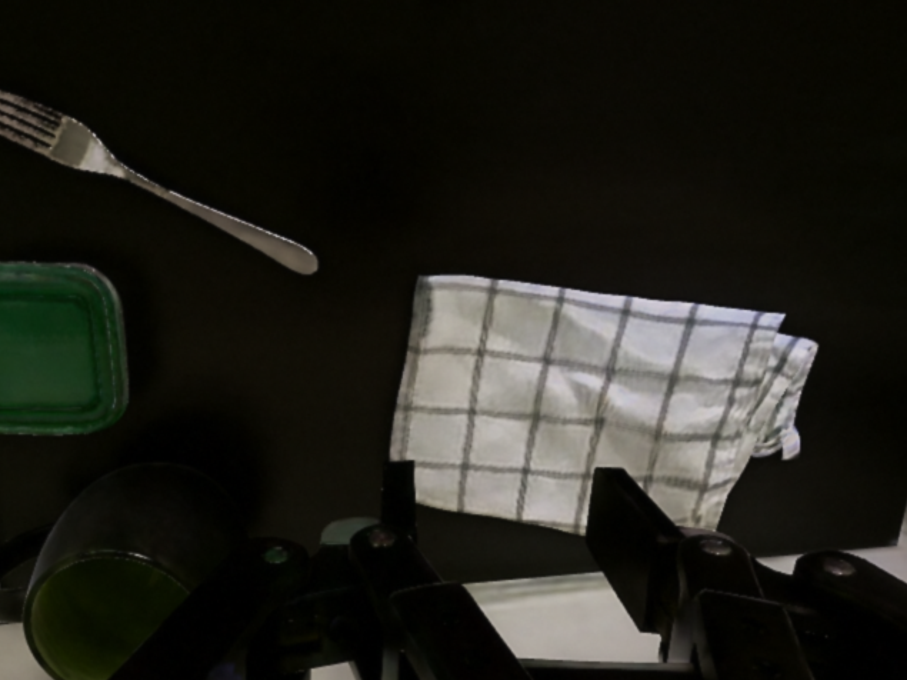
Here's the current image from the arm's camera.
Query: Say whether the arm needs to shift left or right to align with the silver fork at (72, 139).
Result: Left
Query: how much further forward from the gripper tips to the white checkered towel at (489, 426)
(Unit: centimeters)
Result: 21.8 cm
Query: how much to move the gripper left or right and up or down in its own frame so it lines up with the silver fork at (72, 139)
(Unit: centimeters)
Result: Left by 18.5 cm, up by 9.7 cm
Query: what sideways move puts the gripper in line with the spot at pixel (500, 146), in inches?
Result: Right by 1.3 in
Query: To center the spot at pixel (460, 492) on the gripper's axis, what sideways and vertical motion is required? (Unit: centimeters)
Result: Right by 2.0 cm, down by 10.3 cm
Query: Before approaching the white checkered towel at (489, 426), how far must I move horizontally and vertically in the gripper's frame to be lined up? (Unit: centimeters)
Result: Right by 3.5 cm, down by 6.1 cm
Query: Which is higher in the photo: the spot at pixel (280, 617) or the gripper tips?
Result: The gripper tips
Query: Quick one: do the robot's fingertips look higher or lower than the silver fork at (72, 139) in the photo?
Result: Lower
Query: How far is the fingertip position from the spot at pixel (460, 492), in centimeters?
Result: 24.1 cm
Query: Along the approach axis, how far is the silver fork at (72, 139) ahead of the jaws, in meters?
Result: 0.206 m
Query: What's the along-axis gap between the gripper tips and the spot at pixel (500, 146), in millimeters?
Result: 220 mm
